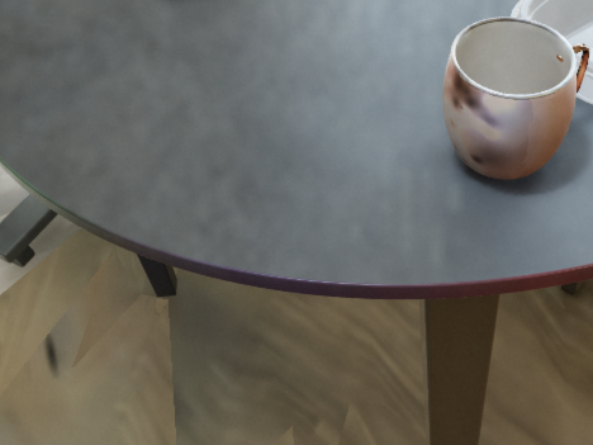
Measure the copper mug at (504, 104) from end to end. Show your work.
Real size ~ 12.1 cm
Opposite edges: (484, 174), (529, 20)
Size in the image = sqrt((529 - 484)**2 + (174 - 20)**2) = 160 px
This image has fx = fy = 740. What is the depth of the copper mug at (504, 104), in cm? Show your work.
Depth = focal length * real size / size in the image = 740 * 12.1 / 160 = 56.0 cm
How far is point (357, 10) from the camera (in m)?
0.76
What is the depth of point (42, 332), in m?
1.41
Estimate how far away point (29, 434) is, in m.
1.27
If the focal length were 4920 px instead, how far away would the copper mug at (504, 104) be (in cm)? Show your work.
Depth = focal length * real size / size in the image = 4920 * 12.1 / 160 = 372.1 cm
